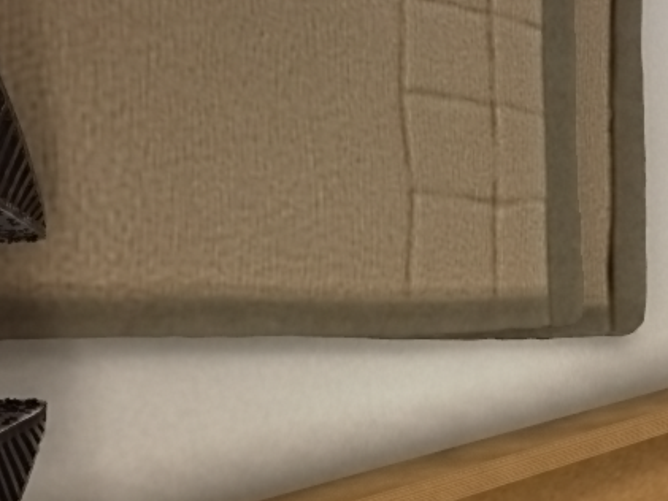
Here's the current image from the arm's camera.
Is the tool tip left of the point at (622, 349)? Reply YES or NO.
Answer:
YES
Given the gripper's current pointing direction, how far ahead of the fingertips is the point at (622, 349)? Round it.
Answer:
14cm
